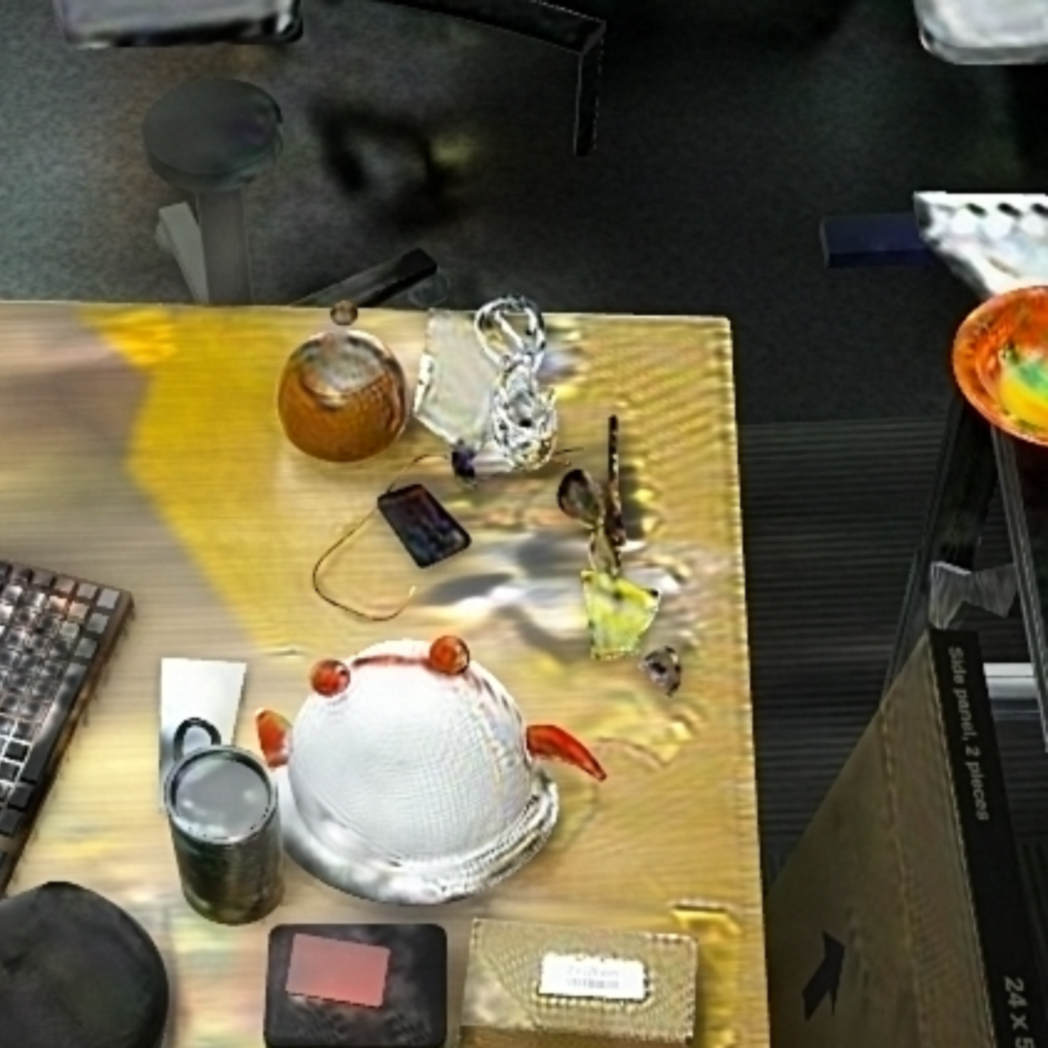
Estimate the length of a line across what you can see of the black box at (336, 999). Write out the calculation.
Physical span ≈ 12.4 cm
Edges: (266, 999), (446, 999)
Apparent span = 446 − 266 = 180 px
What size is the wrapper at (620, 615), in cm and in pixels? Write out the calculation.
Physical span ≈ 5.3 cm
Edges: (586, 615), (653, 615)
Apparent span = 653 − 586 = 67 px
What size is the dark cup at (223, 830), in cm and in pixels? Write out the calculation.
Physical span ≈ 15.1 cm
Edges: (214, 727), (233, 926)
Apparent span = √((233 − 214)² + (926 − 727)²) = 200 px
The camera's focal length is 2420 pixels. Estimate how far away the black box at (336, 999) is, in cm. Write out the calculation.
Depth = focal length × physical span / apparent span = 2420 × 12.4 / 180 = 166.7 cm
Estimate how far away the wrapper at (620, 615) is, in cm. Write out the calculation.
Depth = focal length × physical span / apparent span = 2420 × 5.3 / 67 = 191.4 cm
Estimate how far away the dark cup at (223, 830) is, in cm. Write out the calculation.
Depth = focal length × physical span / apparent span = 2420 × 15.1 / 200 = 182.7 cm
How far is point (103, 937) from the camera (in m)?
1.704
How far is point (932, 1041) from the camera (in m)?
1.909
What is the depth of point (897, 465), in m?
2.945
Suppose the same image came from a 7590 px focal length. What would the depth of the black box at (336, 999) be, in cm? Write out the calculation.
Depth = focal length × physical span / apparent span = 7590 × 12.4 / 180 = 522.9 cm
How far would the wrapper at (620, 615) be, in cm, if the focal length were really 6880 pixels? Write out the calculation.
Depth = focal length × physical span / apparent span = 6880 × 5.3 / 67 = 544.2 cm
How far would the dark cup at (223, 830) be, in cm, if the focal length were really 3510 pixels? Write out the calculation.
Depth = focal length × physical span / apparent span = 3510 × 15.1 / 200 = 265.0 cm
